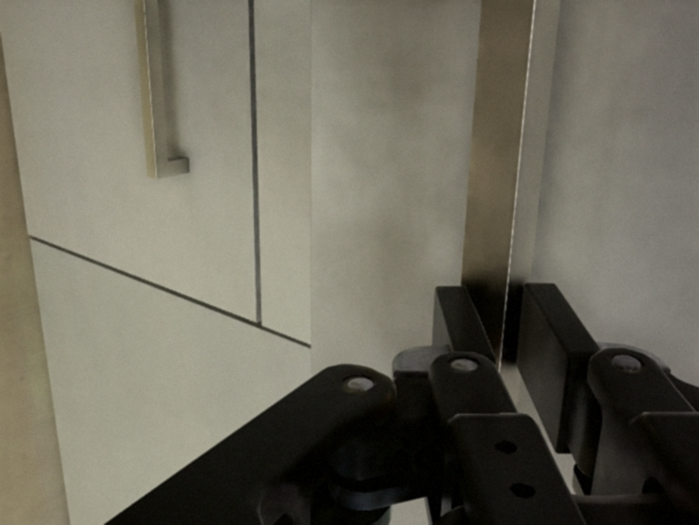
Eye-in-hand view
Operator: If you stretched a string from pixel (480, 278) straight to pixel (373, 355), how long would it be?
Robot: 79 millimetres.
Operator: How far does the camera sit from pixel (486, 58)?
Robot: 148 millimetres.
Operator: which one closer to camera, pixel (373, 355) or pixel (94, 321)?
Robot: Pixel (373, 355).
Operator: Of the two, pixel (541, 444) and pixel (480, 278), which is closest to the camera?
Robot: Pixel (541, 444).
